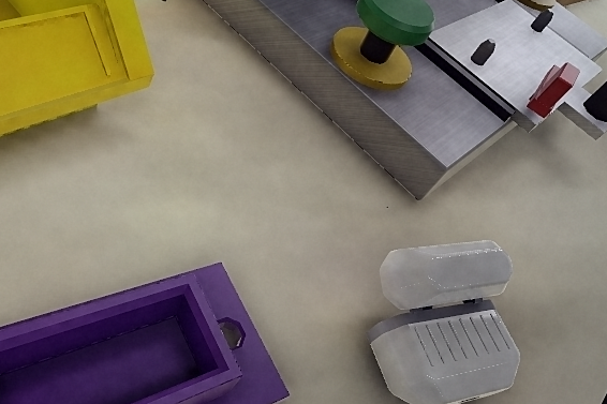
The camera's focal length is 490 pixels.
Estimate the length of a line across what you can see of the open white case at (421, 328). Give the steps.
Real size ≈ 5.1 cm
Opposite edges: (366, 334), (501, 321)
Apparent size = √((501 − 366)² + (334 − 321)²) = 136 px
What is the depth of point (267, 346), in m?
0.169
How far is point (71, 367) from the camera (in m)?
0.143
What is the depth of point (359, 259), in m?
0.202
